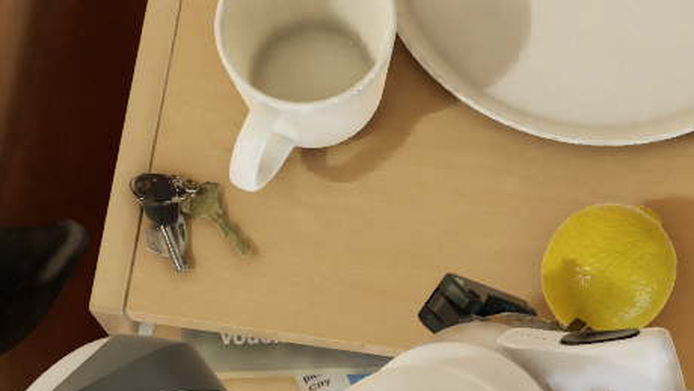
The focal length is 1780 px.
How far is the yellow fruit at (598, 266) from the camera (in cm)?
91.7
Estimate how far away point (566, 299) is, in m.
0.917
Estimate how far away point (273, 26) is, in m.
0.991
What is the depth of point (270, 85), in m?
0.997
